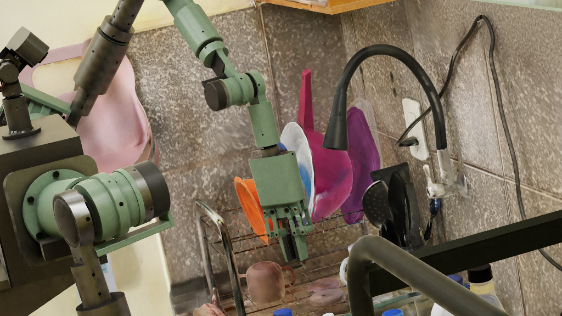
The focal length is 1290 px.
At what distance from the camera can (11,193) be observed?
6.590 feet

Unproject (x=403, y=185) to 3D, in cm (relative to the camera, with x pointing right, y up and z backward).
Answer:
(24.6, -5.5, -257.9)

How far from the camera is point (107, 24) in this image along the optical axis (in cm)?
252.7

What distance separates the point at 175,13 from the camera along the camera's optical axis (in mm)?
2513

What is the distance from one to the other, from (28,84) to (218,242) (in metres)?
0.527

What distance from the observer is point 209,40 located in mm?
2444

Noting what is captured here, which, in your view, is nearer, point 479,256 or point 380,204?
point 479,256

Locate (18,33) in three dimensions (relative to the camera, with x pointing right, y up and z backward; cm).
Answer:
(-45.5, 21.7, -223.2)

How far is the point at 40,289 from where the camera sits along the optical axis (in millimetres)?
2214

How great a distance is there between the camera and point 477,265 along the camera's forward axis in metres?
1.789

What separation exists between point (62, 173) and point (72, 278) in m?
0.266

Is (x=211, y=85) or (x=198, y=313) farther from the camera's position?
(x=198, y=313)

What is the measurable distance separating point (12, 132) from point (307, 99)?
0.724 meters

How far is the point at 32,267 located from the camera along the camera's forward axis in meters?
2.131

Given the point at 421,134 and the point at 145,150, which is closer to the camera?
the point at 421,134

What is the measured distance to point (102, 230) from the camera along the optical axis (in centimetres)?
182.1

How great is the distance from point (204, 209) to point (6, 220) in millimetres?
682
